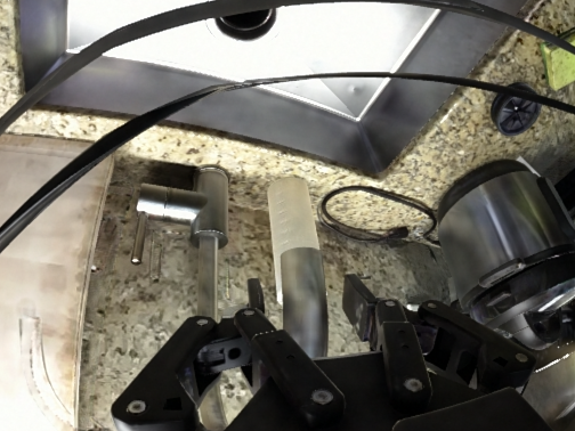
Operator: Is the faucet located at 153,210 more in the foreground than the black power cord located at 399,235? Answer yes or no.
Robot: yes
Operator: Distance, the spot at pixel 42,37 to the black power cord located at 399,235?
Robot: 65.7 centimeters
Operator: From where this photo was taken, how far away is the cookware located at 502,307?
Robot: 36.2 centimeters
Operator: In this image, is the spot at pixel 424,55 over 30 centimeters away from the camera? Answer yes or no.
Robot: yes
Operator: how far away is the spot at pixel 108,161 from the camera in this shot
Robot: 33.8 centimeters
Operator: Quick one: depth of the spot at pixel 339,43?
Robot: 44.4 centimeters
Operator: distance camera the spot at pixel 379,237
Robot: 57.7 centimeters
